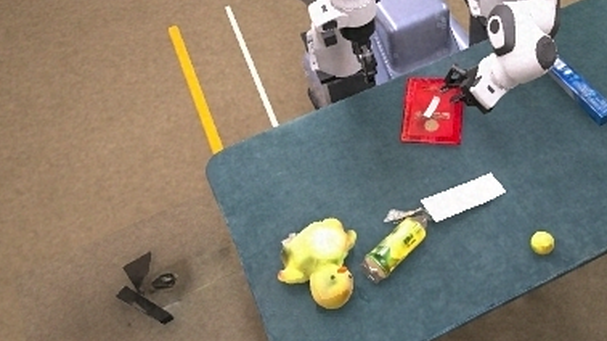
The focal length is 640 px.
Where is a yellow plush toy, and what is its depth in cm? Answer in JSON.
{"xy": [328, 238], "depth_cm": 142.3}
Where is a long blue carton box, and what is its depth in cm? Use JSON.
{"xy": [593, 103], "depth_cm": 163.4}
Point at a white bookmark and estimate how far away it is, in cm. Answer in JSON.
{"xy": [484, 187], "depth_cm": 156.2}
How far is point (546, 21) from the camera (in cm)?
141.3
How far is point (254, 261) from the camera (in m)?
1.516
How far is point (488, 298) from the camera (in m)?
1.420
